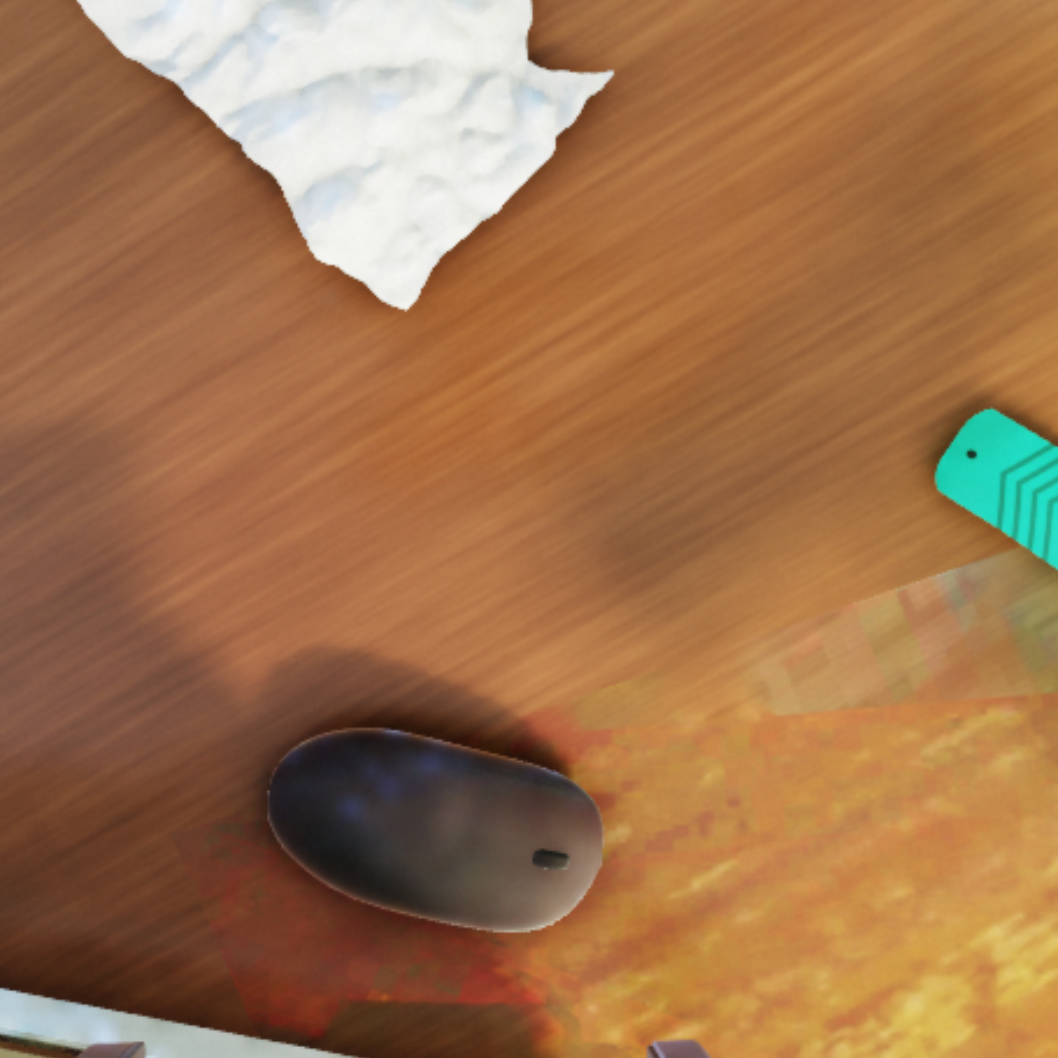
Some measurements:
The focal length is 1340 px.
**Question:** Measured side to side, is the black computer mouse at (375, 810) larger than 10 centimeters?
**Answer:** Nope

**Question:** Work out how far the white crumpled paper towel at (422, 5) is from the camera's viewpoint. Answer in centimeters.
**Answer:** 40.9 centimeters

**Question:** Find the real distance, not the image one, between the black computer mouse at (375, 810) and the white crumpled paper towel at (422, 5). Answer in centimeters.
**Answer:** 25.6 centimeters

